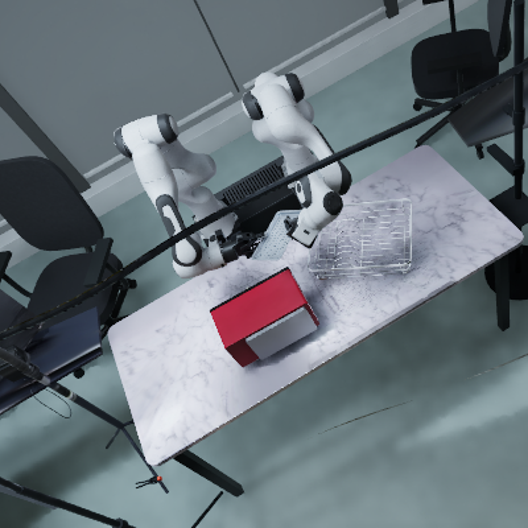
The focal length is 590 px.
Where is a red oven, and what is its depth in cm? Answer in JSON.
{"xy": [251, 308], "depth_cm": 207.2}
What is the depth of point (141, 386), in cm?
224.1
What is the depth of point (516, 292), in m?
2.843
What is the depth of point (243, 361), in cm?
211.9
